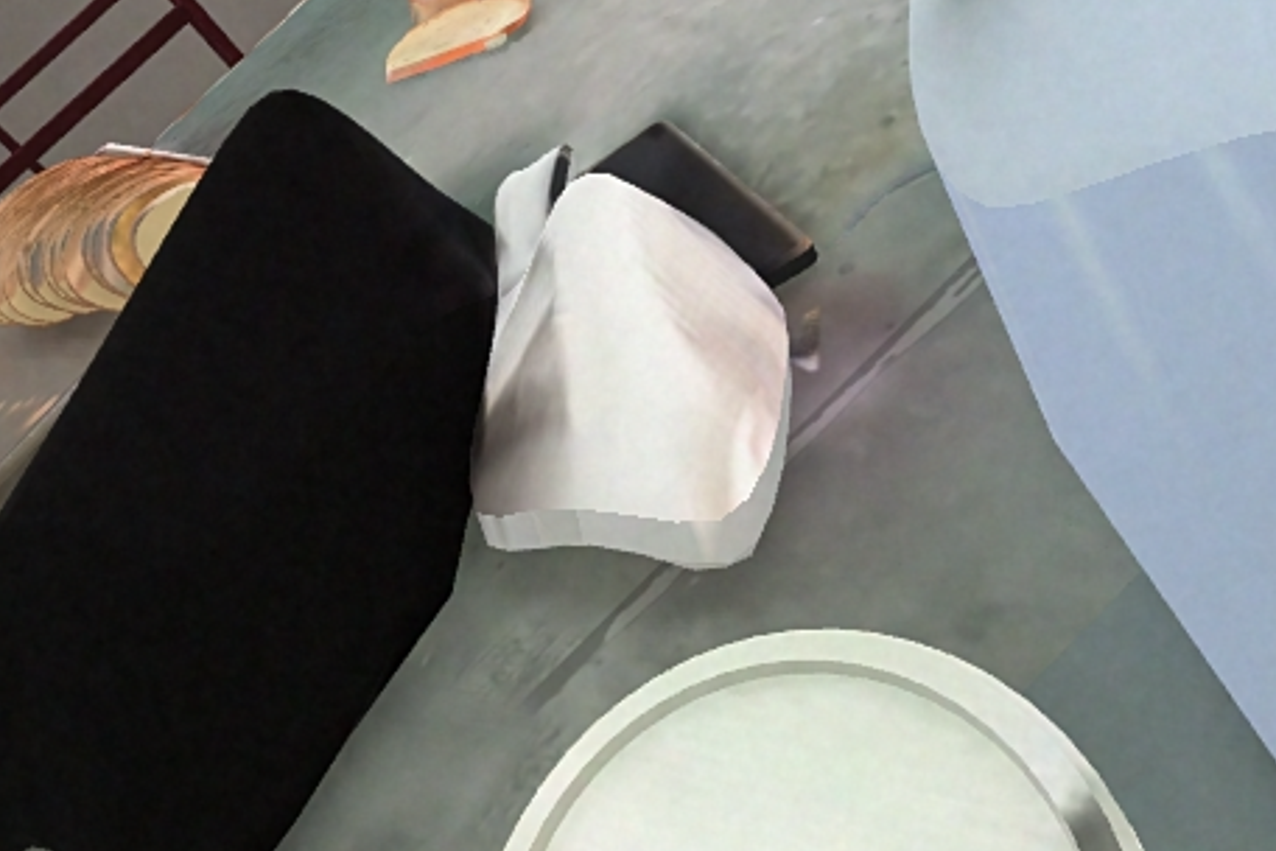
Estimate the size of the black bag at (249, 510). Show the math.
Real size ≈ 30.5 cm
Edge pixels: (45, 849), (442, 193)
Size in pixels = √((442 − 45)² + (849 − 193)²) = 767 px
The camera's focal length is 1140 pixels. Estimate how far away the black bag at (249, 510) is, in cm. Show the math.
Depth = focal length × real size ÷ size in pixels = 1140 × 30.5 ÷ 767 = 45.3 cm
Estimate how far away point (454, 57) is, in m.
0.767
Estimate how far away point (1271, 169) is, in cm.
21.0
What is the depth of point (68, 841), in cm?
41.0
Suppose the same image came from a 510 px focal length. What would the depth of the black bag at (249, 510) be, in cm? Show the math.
Depth = focal length × real size ÷ size in pixels = 510 × 30.5 ÷ 767 = 20.3 cm
